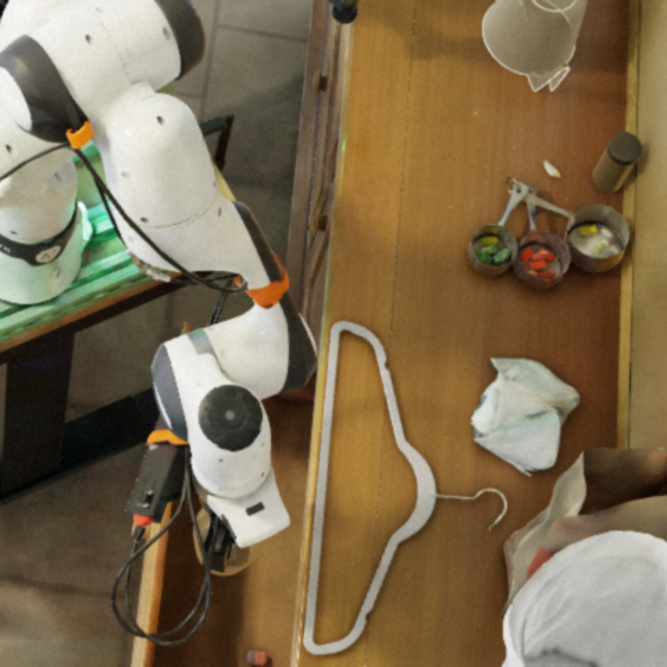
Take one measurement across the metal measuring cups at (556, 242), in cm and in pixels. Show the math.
Real size ≈ 17.4 cm
Edge pixels: (493, 223), (619, 261)
Size in pixels = √((619 − 493)² + (261 − 223)²) = 132 px
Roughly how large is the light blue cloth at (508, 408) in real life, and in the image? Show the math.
Real size ≈ 11.0 cm
Edge pixels: (480, 397), (559, 429)
Size in pixels = √((559 − 480)² + (429 − 397)²) = 85 px
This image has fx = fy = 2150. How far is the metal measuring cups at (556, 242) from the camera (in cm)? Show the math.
Distance from the camera = focal length × real size ÷ size in pixels = 2150 × 17.4 ÷ 132 = 283.4 cm
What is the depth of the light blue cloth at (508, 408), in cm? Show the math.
Distance from the camera = focal length × real size ÷ size in pixels = 2150 × 11.0 ÷ 85 = 278.2 cm
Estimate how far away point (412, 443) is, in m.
2.694
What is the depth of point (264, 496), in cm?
238.8
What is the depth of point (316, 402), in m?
2.705
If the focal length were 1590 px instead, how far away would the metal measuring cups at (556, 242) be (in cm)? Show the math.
Distance from the camera = focal length × real size ÷ size in pixels = 1590 × 17.4 ÷ 132 = 209.6 cm
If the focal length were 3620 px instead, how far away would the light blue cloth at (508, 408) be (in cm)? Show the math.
Distance from the camera = focal length × real size ÷ size in pixels = 3620 × 11.0 ÷ 85 = 468.5 cm
